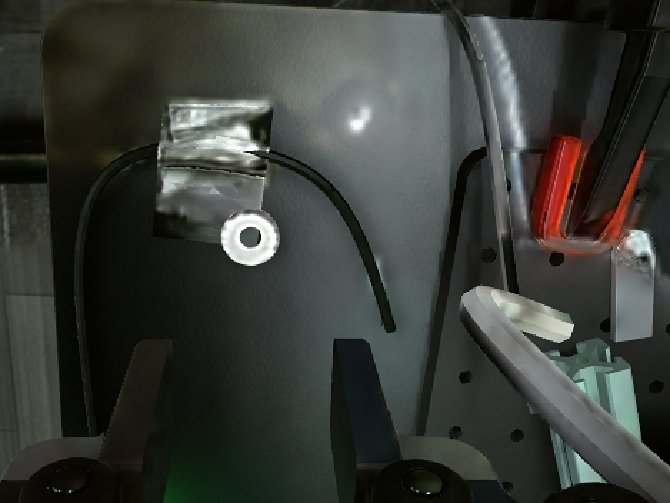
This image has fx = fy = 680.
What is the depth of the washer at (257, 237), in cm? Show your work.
Actual span ≈ 2.2 cm
Endpoints: (221, 237), (280, 237)
Span in the image = 280 − 221 = 59 px
Distance = focal length × actual span / span in the image = 680 × 2.2 / 59 = 25.4 cm
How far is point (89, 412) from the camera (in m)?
0.285
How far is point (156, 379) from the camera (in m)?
0.109
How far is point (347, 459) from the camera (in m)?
0.100
